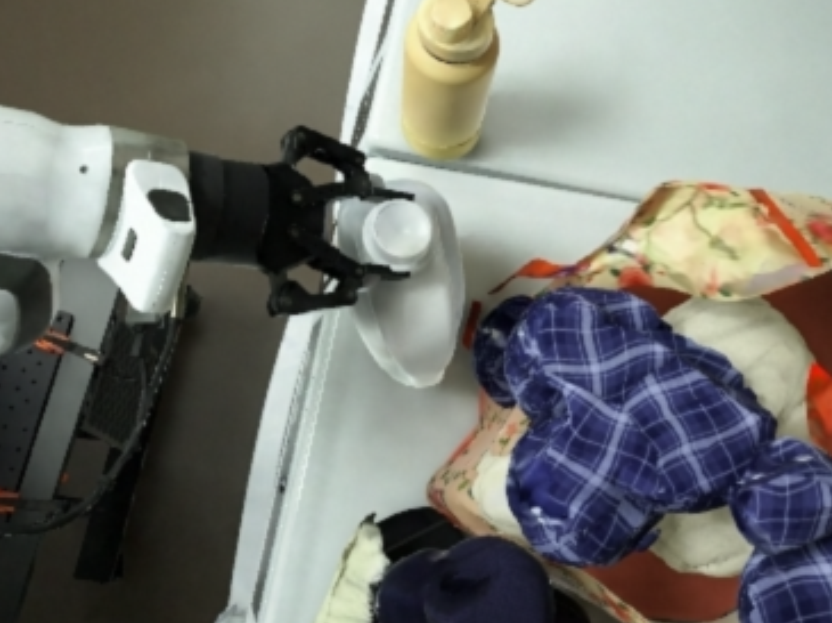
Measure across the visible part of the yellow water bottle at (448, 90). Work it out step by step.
Actual span ≈ 8.5 cm
Endpoints: (403, 81), (487, 98)
Apparent span = √((487 − 403)² + (98 − 81)²) = 86 px
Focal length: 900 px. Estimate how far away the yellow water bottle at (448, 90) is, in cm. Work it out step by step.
Depth = focal length × actual span ÷ apparent span = 900 × 8.5 ÷ 86 = 89.0 cm
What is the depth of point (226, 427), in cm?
197.5
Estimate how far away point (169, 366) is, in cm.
191.5
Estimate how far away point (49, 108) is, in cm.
210.2
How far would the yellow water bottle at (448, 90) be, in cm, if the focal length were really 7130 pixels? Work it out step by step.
Depth = focal length × actual span ÷ apparent span = 7130 × 8.5 ÷ 86 = 704.7 cm
